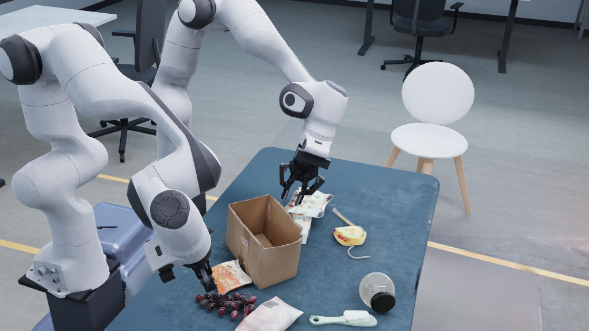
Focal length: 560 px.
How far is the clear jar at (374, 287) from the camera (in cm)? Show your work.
True size: about 9.2 cm
Edges: (360, 295), (391, 279)
Size in pixels = sqrt((391 - 360)^2 + (295 - 279)^2) = 35 px
Depth = focal length * true size / size in pixels = 560 * 9.2 / 35 = 147.2 cm
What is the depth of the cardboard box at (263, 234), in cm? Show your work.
True size: about 27.5 cm
Edges: (238, 201), (294, 276)
Size in pixels = sqrt((294 - 238)^2 + (276 - 201)^2) = 94 px
Depth = focal length * true size / size in pixels = 560 * 27.5 / 94 = 163.8 cm
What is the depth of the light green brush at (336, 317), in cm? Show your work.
True size: about 17.1 cm
Edges: (309, 316), (376, 319)
Size in pixels = sqrt((376 - 309)^2 + (319 - 316)^2) = 67 px
Depth = focal length * true size / size in pixels = 560 * 17.1 / 67 = 142.9 cm
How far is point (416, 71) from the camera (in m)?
3.14
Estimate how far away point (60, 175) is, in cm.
132.1
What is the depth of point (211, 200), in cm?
331.0
